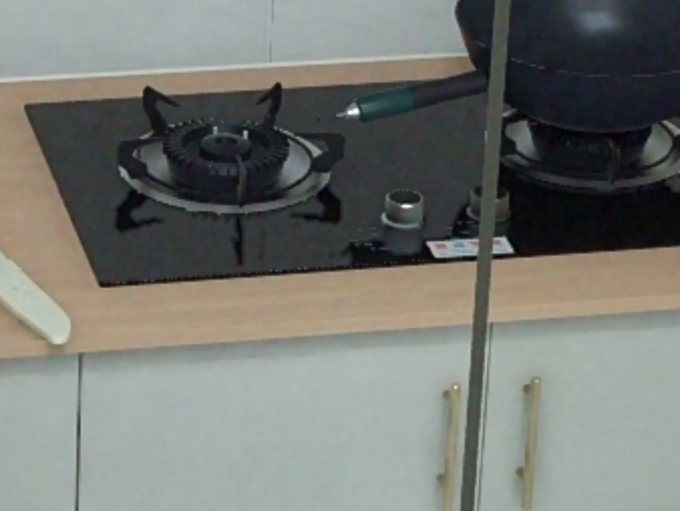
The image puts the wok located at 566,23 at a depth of 4.2 m.
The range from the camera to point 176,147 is 4.0 m.
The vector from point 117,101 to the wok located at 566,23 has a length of 0.5 m.
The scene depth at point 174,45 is 4.3 m.
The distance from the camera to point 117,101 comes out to 4.2 m.
